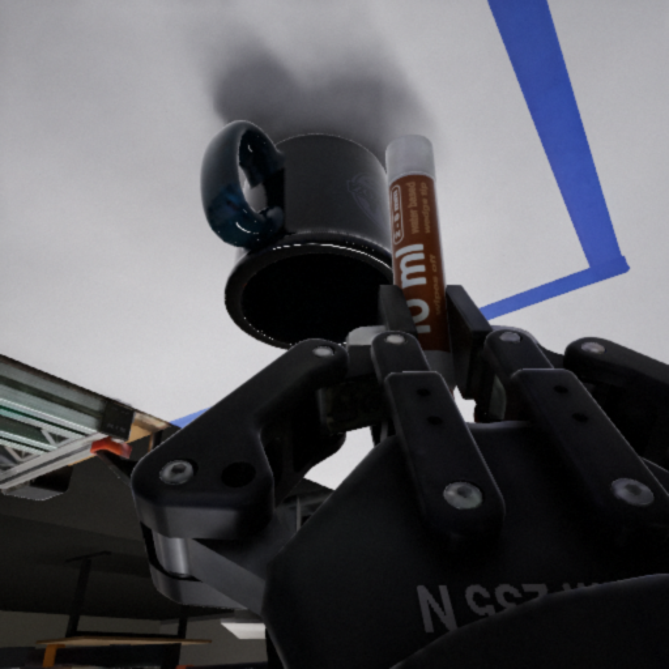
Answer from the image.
Input: How far is the marker at (417, 248) to the spot at (228, 229)?
A) 221 mm
B) 118 mm
C) 416 mm
D) 62 mm
Output: B
Input: What distance separates the spot at (318, 583) from the spot at (285, 358)?
A) 57 mm
B) 17 mm
C) 31 mm
Output: A
Input: In the actual world, the spot at (404, 234) is how far from the spot at (234, 327)?
A) 182 mm
B) 105 mm
C) 553 mm
D) 317 mm
Output: D
Input: Between the spot at (229, 237) and the spot at (388, 356), how far is it?
A) 157 mm
B) 254 mm
C) 412 mm
Output: A
Input: Is the spot at (388, 356) in front of the marker at (417, 248), as seen from the camera?
A) Yes
B) No
Output: A
Input: Say the depth of the spot at (404, 234).
A) 168 mm
B) 272 mm
C) 104 mm
Output: A
Input: What depth would a depth sensor at the camera report for the spot at (318, 583)?
A) 69 mm
B) 48 mm
Output: A
Input: The spot at (234, 327) vs the spot at (228, 229): is the first one nearer the camera?
A) Yes
B) No
Output: B
